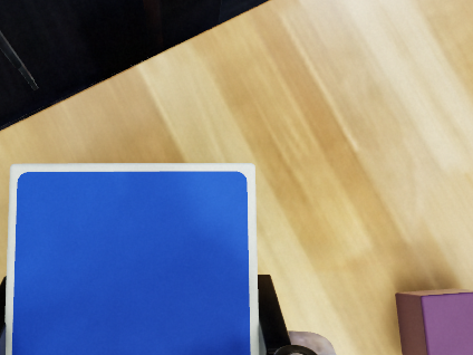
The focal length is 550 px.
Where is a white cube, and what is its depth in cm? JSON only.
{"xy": [99, 264], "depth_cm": 15.4}
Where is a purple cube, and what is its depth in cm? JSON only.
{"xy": [461, 324], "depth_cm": 19.7}
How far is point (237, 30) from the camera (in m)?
0.24
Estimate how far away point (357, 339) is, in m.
0.22
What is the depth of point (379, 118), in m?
0.23
